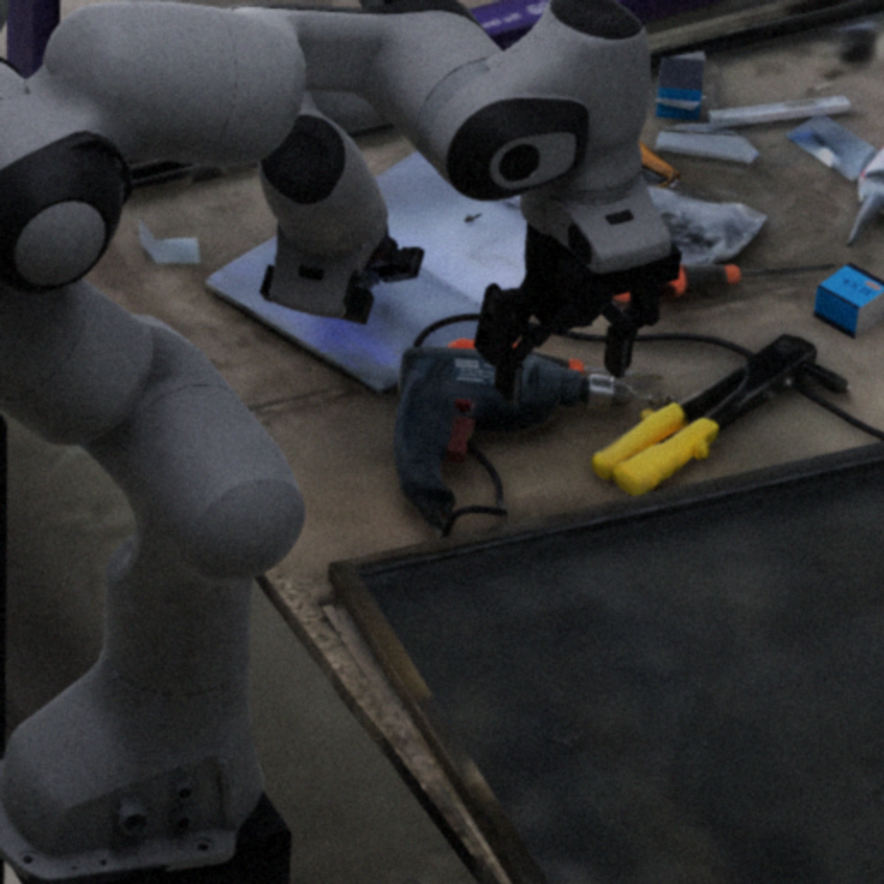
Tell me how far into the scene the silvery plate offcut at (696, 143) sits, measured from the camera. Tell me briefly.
The camera sees the silvery plate offcut at (696, 143) at a depth of 4.76 m.
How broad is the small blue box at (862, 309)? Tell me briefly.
The physical width of the small blue box at (862, 309) comes out to 0.07 m.
